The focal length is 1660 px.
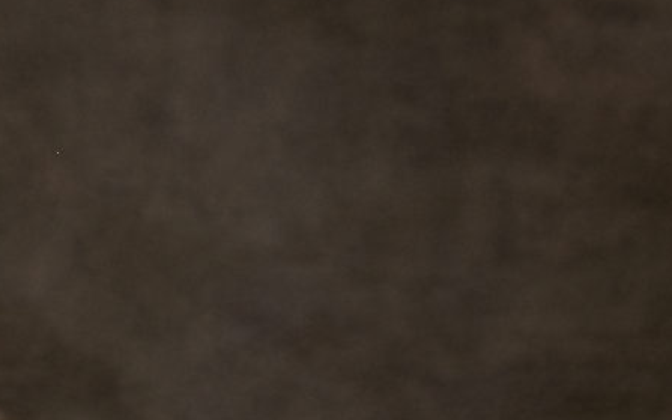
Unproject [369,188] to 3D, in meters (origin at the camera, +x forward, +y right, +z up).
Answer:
(0.082, 0.002, 0.001)

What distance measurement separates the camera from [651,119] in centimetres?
8.4

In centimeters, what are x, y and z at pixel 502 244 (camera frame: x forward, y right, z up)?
(8.4, 0.8, -0.2)

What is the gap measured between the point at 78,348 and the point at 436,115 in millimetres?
22

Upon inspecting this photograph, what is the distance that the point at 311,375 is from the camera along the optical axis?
0.285 feet

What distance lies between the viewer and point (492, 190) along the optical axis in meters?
0.083

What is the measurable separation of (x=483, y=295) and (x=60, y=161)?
0.074 feet

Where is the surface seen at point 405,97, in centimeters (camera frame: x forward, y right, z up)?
(8.0, 0.3, 0.5)

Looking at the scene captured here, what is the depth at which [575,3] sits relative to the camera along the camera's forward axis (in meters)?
0.081

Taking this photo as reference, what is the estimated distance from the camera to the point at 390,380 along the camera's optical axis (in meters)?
0.088

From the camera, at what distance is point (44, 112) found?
8.2cm

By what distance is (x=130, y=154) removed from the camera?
0.082 meters

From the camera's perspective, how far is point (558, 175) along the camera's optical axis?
0.274 ft

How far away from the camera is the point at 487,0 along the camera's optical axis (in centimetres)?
7.9

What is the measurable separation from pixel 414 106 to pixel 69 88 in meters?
0.017
